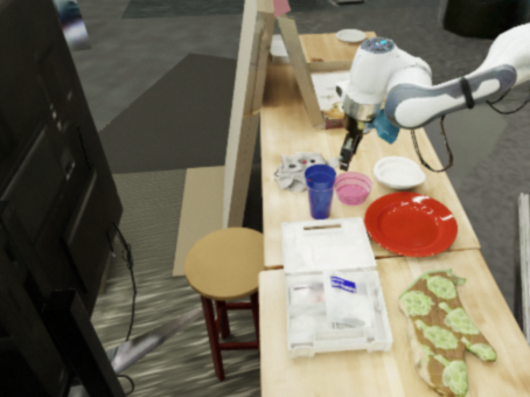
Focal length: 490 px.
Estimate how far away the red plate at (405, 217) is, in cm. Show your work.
Physical span ≈ 26.1 cm
Edges: (364, 224), (457, 224)
Span in the image = 457 - 364 = 93 px
Distance = focal length * physical span / span in the image = 490 * 26.1 / 93 = 137.5 cm
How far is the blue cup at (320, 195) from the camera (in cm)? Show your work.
Physical span ≈ 16.1 cm
Edges: (320, 163), (320, 219)
Span in the image = 219 - 163 = 56 px
Distance = focal length * physical span / span in the image = 490 * 16.1 / 56 = 140.9 cm
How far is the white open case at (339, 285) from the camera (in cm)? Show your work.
Physical span ≈ 23.4 cm
Edges: (286, 290), (380, 283)
Span in the image = sqrt((380 - 286)^2 + (290 - 283)^2) = 94 px
Distance = focal length * physical span / span in the image = 490 * 23.4 / 94 = 122.0 cm
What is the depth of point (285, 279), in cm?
124.2
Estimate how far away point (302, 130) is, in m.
1.790
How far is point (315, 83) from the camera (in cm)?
206.1
